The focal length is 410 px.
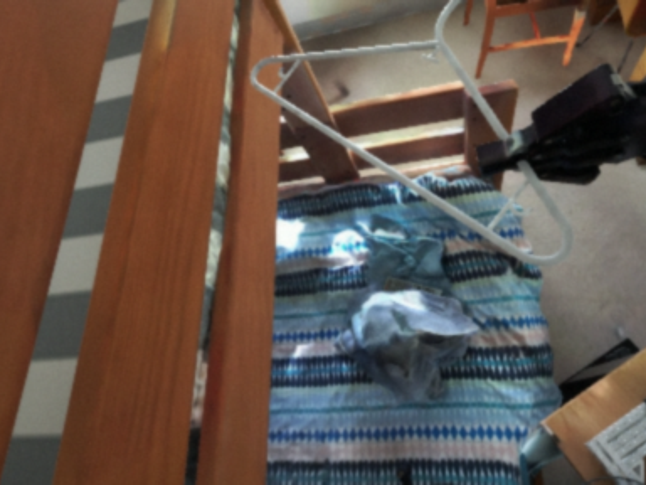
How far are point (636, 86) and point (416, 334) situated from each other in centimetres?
89.1

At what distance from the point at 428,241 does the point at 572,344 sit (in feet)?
2.951

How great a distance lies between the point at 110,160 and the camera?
61.8cm

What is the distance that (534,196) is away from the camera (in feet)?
6.276

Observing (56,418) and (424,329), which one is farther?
(424,329)

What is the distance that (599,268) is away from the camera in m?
1.712

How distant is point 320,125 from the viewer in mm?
431

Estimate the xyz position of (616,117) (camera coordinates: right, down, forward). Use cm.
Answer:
(20.5, -8.7, 26.7)

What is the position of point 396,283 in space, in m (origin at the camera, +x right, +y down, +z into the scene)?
(0.246, 0.135, 1.313)

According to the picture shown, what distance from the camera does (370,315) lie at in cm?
121.7

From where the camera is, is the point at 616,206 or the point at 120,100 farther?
the point at 616,206

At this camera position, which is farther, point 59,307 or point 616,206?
point 616,206

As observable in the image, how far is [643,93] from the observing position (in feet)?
0.843

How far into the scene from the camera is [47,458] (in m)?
0.477

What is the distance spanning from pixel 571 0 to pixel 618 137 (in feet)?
6.528

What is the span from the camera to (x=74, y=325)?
53.1 centimetres

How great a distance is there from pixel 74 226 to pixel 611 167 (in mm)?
2162

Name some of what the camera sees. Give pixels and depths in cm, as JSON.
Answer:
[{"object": "teal cloth", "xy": [409, 255], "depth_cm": 132.9}, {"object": "grey cloth", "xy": [404, 339], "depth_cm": 109.0}, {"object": "wooden chair", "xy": [498, 9], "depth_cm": 183.6}]
